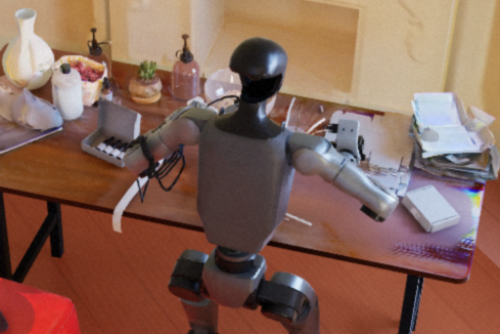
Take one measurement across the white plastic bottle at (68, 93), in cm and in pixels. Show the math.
Actual size ≈ 7.3 cm
Opposite edges: (53, 95), (81, 92)
Size in pixels = √((81 - 53)² + (95 - 92)²) = 28 px
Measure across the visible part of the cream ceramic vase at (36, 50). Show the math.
Actual size ≈ 12.3 cm
Opposite edges: (9, 43), (54, 56)
Size in pixels = √((54 - 9)² + (56 - 43)²) = 47 px
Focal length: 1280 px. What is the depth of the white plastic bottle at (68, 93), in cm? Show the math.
Depth = focal length × actual size / size in pixels = 1280 × 7.3 / 28 = 333.7 cm
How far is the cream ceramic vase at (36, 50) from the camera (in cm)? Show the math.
Depth = focal length × actual size / size in pixels = 1280 × 12.3 / 47 = 335.0 cm
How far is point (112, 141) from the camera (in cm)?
330.3
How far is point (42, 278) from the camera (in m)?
3.927
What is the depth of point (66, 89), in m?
3.324
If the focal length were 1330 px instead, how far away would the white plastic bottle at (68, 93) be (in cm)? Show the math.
Depth = focal length × actual size / size in pixels = 1330 × 7.3 / 28 = 346.8 cm
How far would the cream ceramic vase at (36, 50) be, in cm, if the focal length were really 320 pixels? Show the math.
Depth = focal length × actual size / size in pixels = 320 × 12.3 / 47 = 83.7 cm
